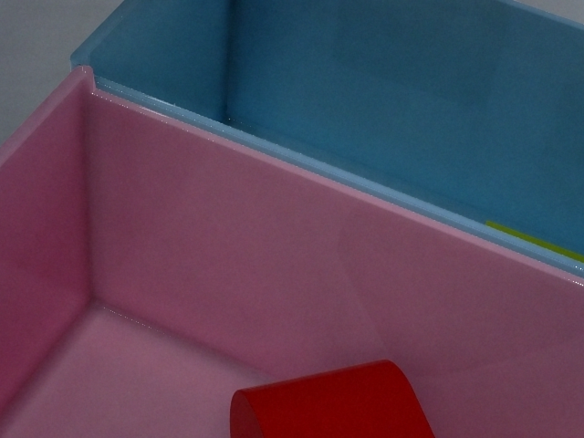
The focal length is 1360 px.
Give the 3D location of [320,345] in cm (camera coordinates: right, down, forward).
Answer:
(0.6, 2.8, 30.2)

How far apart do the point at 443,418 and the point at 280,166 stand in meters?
0.071

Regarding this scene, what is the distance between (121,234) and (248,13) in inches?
2.99

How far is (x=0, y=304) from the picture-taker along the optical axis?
0.926ft

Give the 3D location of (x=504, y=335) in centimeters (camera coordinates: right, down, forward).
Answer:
(4.3, 2.3, 27.4)

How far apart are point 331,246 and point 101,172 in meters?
0.055

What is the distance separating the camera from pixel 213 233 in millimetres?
294

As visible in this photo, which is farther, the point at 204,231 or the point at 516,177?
the point at 516,177

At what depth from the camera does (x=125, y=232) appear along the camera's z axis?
1.008 ft

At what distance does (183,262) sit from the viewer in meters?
0.305

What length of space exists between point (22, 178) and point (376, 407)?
83mm

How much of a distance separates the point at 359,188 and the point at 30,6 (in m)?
0.181

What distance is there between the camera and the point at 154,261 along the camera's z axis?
309mm

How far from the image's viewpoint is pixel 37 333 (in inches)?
12.07

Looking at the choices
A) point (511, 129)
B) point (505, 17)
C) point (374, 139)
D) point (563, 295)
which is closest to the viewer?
point (563, 295)

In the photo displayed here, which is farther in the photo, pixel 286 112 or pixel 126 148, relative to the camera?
pixel 286 112

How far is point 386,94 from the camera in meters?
0.348

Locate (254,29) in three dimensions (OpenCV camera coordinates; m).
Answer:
(-0.010, -0.049, 0.353)

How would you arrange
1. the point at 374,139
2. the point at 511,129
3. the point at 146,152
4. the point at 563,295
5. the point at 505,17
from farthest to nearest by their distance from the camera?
the point at 374,139
the point at 511,129
the point at 505,17
the point at 146,152
the point at 563,295

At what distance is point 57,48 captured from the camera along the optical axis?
0.401 meters

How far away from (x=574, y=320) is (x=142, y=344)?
110mm

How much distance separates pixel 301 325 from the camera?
301 mm

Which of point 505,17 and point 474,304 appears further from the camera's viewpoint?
point 505,17
